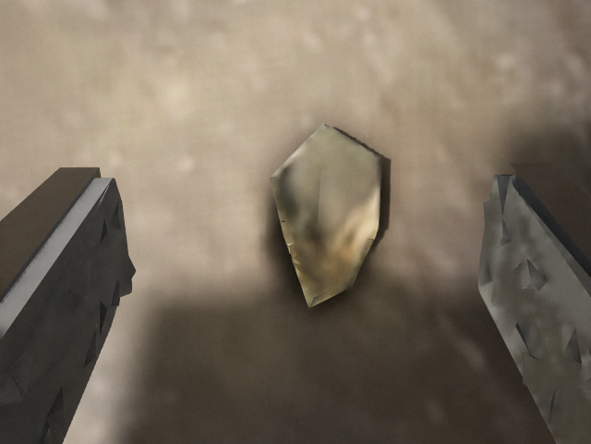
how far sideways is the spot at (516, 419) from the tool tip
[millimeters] The lateral offset of the spot at (516, 419) from the gripper fingertips is 43 mm right.
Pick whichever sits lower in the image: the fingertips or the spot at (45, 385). The spot at (45, 385) is lower in the image.
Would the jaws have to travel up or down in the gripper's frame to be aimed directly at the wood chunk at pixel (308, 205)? For pointing at the wood chunk at pixel (308, 205), the required vertical shift in the tool frame is down.
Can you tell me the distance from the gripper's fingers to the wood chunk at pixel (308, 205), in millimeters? The distance from the fingertips to the wood chunk at pixel (308, 205) is 48 mm.
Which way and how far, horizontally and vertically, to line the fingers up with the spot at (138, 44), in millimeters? The horizontal and vertical correction to target the spot at (138, 44) is 35 mm left and 7 mm up.
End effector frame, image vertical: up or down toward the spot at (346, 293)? In the wrist camera image, pointing straight at the spot at (346, 293) requires the gripper to move down.
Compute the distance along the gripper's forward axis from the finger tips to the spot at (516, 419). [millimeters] Along the tool axis, the spot at (516, 419) sits beyond the tool tip by 30 mm.
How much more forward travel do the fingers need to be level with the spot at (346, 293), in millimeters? The axial distance from the jaws to the spot at (346, 293) is 43 mm.
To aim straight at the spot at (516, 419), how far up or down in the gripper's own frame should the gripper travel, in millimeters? From the hand camera's perspective, the spot at (516, 419) is offset from the gripper centerline by 58 mm down.
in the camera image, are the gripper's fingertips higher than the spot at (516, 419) Yes.
